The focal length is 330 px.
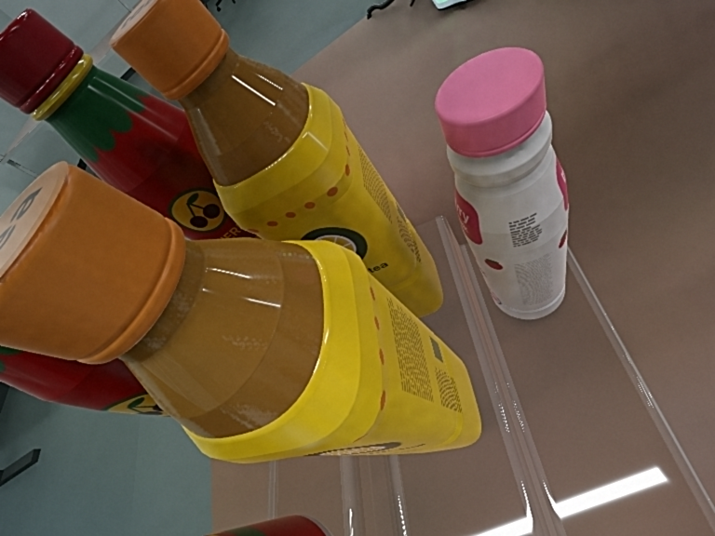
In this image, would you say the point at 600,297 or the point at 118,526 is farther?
the point at 118,526

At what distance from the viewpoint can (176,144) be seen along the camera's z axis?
0.15 m

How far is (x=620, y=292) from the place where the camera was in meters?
0.27

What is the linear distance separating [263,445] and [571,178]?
0.38 meters

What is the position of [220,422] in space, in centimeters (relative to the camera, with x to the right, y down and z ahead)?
(-3.0, 3.4, 7.1)

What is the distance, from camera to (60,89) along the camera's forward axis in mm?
127

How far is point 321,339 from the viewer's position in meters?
0.08

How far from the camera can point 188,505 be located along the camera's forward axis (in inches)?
48.99

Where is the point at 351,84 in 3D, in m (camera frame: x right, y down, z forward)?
(-0.012, -0.351, 0.621)

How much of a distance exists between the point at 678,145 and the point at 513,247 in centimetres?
26.5

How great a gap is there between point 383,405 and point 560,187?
135 mm

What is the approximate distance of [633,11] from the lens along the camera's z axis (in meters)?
0.38

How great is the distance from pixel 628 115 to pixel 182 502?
5.615ft

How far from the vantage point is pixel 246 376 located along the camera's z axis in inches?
2.62

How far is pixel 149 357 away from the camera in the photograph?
2.47 inches

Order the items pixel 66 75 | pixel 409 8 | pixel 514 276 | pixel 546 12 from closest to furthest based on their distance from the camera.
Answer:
pixel 66 75, pixel 514 276, pixel 546 12, pixel 409 8

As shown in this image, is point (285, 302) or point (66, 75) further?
point (66, 75)
